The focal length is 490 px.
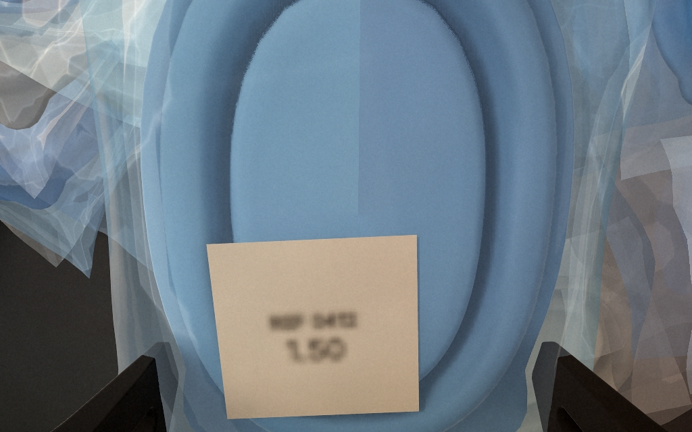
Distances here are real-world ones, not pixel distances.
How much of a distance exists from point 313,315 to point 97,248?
0.720ft

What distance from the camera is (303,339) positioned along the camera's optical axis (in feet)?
0.355

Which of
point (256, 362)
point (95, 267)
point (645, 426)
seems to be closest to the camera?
point (645, 426)

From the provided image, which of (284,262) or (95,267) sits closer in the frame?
(284,262)

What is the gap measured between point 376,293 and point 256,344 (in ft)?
0.095

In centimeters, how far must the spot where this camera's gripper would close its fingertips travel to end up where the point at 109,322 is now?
22.3

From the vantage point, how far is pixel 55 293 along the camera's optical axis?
28.8cm

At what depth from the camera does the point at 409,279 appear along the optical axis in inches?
4.12

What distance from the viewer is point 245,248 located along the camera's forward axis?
0.103 m

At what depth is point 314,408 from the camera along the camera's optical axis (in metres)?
0.112

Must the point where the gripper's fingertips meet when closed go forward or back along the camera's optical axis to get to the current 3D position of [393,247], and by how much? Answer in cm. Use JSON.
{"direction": "back", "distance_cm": 2.1}

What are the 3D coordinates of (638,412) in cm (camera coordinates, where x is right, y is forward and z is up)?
(5.4, 9.1, -3.7)

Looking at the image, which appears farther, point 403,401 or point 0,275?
point 0,275

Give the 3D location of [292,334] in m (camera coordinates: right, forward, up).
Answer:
(-0.012, 0.108, -0.026)

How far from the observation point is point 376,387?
11.1 cm

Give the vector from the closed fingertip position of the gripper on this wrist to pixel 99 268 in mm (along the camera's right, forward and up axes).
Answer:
(-145, 159, 6)

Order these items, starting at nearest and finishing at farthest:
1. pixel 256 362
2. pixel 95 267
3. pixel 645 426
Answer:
pixel 645 426 → pixel 256 362 → pixel 95 267

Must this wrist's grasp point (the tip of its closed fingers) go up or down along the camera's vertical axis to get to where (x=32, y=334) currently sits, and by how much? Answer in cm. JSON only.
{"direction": "down", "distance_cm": 3.5}

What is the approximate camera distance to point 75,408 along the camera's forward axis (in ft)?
1.011

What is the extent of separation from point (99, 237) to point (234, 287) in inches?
8.21

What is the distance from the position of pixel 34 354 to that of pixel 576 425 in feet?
1.011

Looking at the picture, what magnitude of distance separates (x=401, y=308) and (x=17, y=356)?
294 millimetres

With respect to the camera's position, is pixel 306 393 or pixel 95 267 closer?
pixel 306 393

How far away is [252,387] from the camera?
11.1 cm

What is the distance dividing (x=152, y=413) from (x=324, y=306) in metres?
0.047

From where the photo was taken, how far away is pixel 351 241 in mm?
103

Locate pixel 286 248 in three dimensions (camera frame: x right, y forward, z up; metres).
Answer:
(-0.012, 0.103, -0.007)
